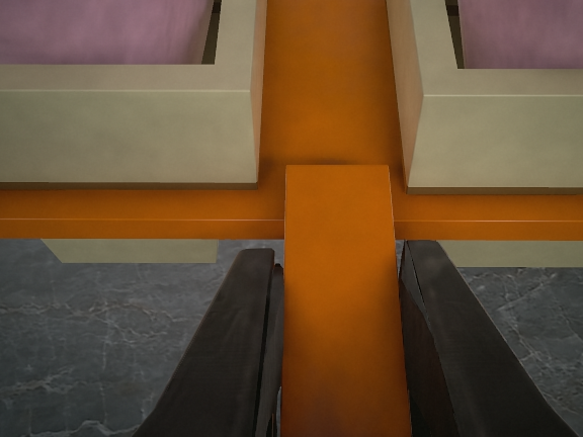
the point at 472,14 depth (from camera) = 10.3cm
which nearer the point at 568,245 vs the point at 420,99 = the point at 420,99
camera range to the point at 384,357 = 8.4cm
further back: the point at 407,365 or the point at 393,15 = the point at 393,15
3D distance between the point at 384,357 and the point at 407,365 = 0.3cm
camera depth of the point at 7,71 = 9.7cm
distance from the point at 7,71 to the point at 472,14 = 6.3cm
